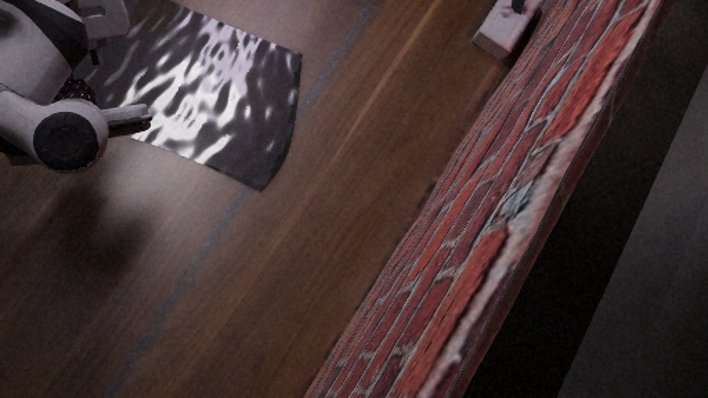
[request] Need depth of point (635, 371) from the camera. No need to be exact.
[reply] The camera is 1.9 m from point (635, 371).
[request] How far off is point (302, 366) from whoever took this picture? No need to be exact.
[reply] 1.3 m.
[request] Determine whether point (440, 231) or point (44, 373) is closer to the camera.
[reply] Point (440, 231) is nearer the lens.
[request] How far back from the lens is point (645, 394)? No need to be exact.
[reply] Roughly 1.8 m from the viewpoint.
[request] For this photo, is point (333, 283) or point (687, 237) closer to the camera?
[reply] It looks like point (333, 283) is nearer.
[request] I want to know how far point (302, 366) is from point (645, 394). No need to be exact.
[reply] It's about 1.0 m.
